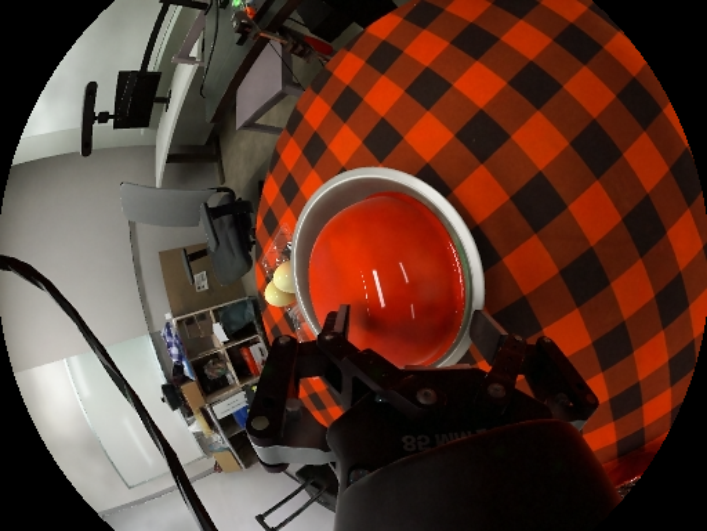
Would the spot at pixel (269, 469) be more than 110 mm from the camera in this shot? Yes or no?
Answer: no
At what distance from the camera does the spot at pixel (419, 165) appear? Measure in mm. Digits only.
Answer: 231
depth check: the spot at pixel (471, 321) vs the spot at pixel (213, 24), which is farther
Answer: spot at pixel (213, 24)
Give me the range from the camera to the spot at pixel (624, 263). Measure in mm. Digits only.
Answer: 117
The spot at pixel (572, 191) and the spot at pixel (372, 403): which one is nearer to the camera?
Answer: spot at pixel (372, 403)
